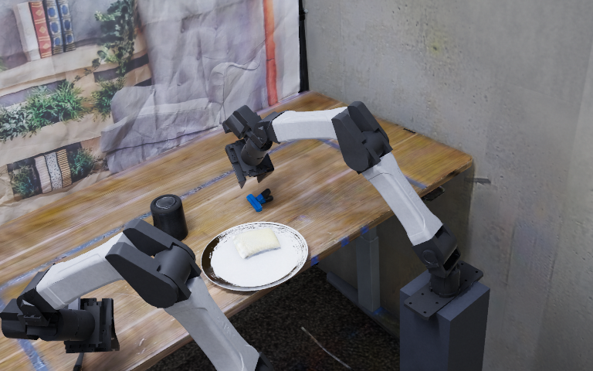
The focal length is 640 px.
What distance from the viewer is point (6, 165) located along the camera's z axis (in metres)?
1.730

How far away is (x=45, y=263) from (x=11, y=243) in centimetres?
15.8

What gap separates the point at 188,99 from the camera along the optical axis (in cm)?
205.0

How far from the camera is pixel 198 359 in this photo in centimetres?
247.5

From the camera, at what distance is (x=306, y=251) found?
155.7 centimetres

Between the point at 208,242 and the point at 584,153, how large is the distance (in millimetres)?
968

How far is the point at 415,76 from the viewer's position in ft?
6.391

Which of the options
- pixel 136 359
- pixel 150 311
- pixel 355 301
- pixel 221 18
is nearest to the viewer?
pixel 136 359

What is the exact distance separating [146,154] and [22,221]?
42.2cm

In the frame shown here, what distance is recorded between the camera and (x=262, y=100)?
89.17 inches

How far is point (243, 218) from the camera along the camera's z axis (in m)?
1.727

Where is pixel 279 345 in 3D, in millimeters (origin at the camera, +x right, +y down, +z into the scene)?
(-64, 618, 2498)

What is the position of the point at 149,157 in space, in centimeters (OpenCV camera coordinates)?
(-46.8, -9.0, 204.9)

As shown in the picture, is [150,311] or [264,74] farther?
[264,74]

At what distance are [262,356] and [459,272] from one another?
503 millimetres

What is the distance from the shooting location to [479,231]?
78.15 inches

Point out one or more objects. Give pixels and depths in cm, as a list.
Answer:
- white plate (260, 265): 155.1 cm
- pale yellow sponge (254, 243): 158.1 cm

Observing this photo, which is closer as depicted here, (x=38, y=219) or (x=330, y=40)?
(x=38, y=219)
